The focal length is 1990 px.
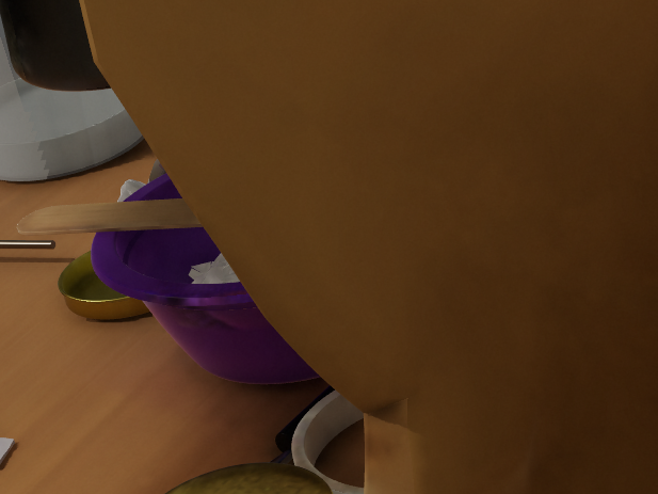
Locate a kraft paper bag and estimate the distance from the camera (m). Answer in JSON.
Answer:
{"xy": [461, 159], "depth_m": 0.579}

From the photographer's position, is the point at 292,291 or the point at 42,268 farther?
the point at 42,268

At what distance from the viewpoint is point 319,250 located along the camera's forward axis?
54.0 cm

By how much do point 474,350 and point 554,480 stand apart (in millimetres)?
57

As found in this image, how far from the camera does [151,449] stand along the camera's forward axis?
76.6 centimetres

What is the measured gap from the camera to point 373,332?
21.91 inches

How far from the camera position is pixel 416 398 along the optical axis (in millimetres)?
572

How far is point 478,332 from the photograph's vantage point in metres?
0.59

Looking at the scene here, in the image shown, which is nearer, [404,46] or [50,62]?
[404,46]

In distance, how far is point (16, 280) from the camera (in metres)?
0.94

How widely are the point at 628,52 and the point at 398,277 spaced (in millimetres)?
96

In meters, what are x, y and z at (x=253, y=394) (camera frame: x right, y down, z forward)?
(-0.030, 0.059, 0.790)

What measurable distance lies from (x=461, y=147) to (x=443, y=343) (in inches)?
2.25

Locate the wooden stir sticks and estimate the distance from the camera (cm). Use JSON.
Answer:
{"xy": [174, 212], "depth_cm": 81.2}

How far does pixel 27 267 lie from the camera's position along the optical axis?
95.0cm

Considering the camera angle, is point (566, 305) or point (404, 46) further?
point (566, 305)

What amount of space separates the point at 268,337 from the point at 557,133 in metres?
0.21

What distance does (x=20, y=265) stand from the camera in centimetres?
95.4

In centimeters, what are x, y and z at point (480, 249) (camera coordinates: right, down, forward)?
(4.5, 0.1, 59.2)
